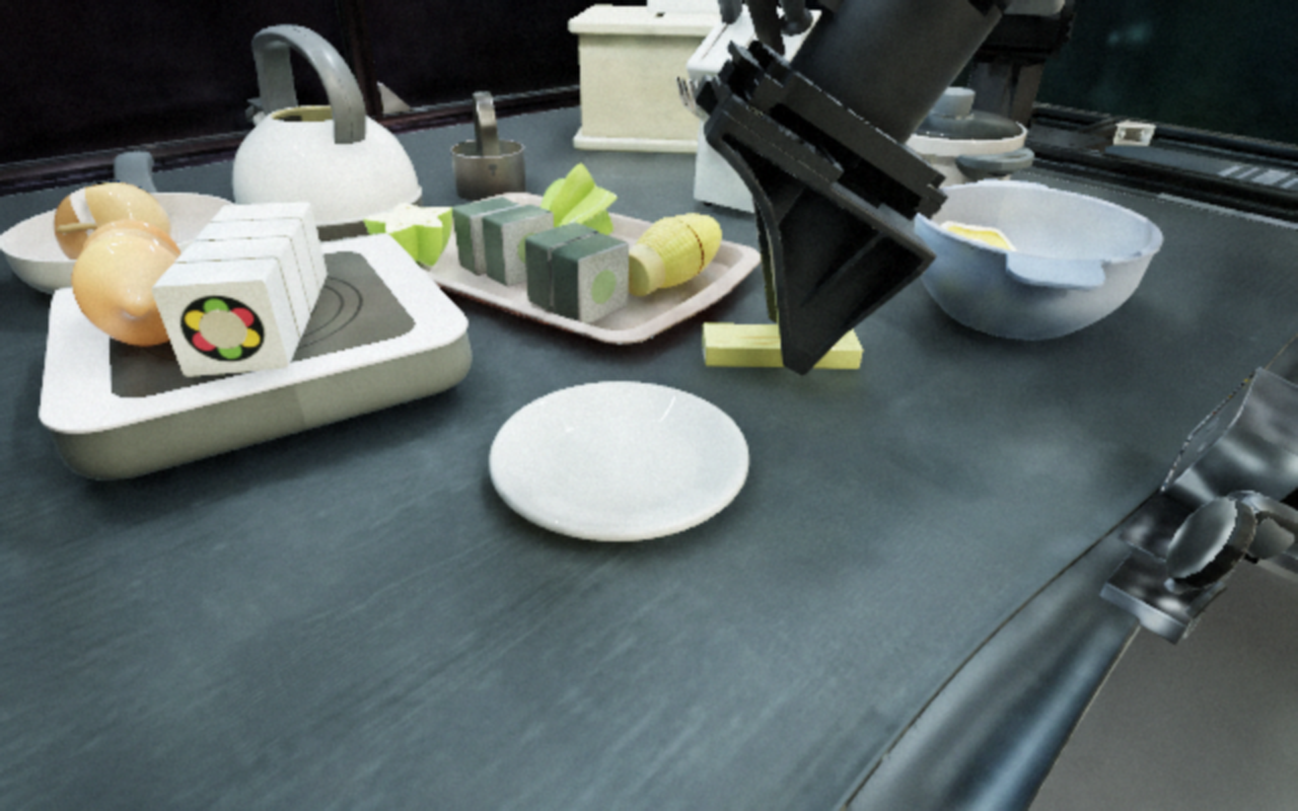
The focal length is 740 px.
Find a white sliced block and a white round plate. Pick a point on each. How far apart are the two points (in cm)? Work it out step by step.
White sliced block: pixel (218, 325), depth ~ 27.1 cm
White round plate: pixel (579, 438), depth ~ 30.4 cm
Difference across the image ~ 13.7 cm
Depth difference = 30.4 - 27.1 = 3.3 cm
Distance = sqrt(difference across the image**2 + depth difference**2) = sqrt(13.7**2 + 3.3**2) = 14.1 cm
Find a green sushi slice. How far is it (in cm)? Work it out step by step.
Pixel: (536, 258)
Opposite edges: (527, 296), (569, 223)
Size in the image = sqrt((569 - 527)**2 + (296 - 223)**2) = 84 px
Real size ~ 4.7 cm
Depth = focal length * real size / size in the image = 740 * 4.7 / 84 = 41.4 cm
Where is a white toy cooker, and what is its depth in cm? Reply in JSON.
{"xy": [142, 428], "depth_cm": 26.2}
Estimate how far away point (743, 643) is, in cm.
22.3
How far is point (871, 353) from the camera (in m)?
0.376
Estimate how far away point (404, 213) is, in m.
0.446
